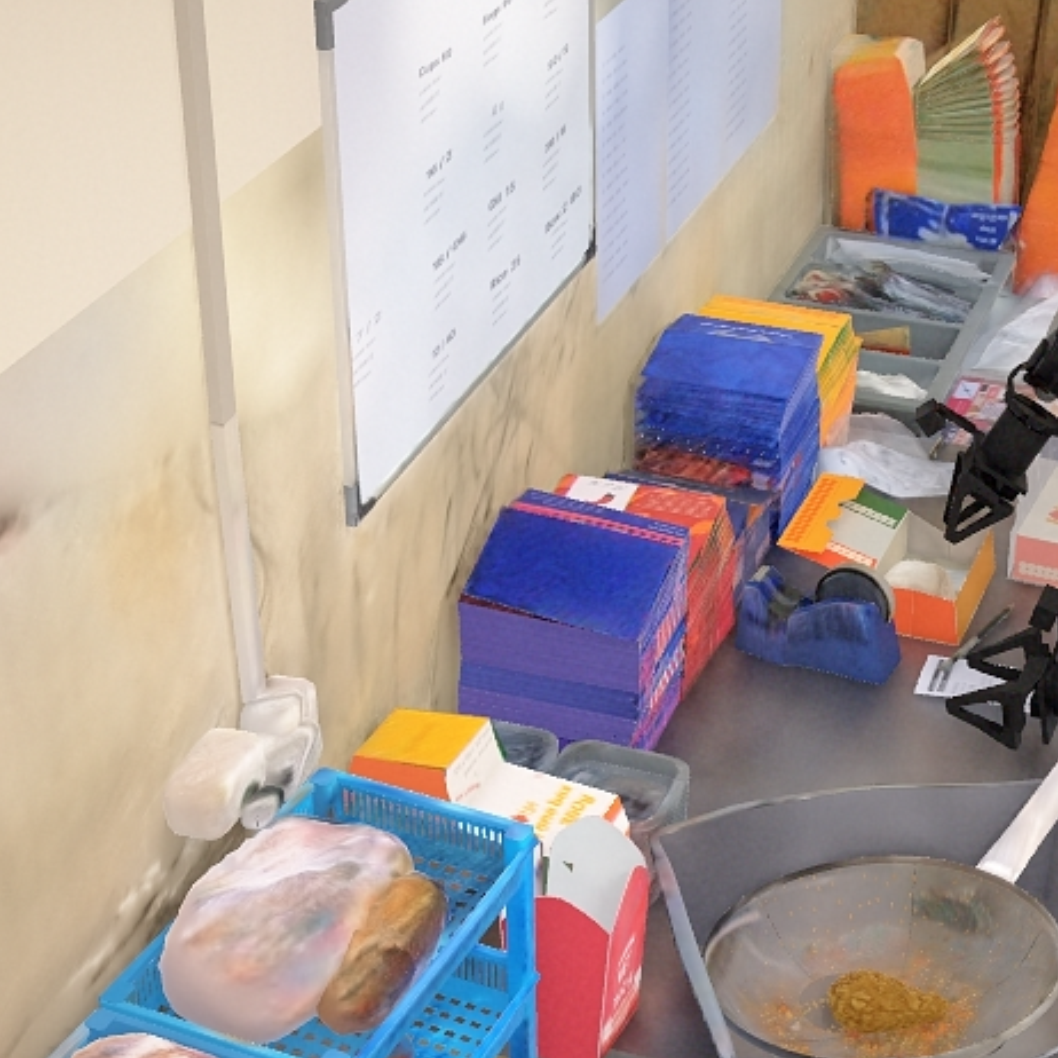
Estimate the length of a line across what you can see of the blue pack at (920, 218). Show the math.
True size ≈ 19.3 cm
Endpoints: (872, 212), (1009, 230)
Size in pixels = √((1009 − 872)² + (230 − 212)²) = 138 px
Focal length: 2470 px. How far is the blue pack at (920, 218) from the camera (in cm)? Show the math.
Distance from the camera = focal length × true size / size in pixels = 2470 × 19.3 / 138 = 345.4 cm
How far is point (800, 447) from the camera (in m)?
2.819
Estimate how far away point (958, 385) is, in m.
3.196
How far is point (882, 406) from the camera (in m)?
3.040
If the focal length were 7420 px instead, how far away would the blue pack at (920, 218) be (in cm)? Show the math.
Distance from the camera = focal length × true size / size in pixels = 7420 × 19.3 / 138 = 1037.7 cm
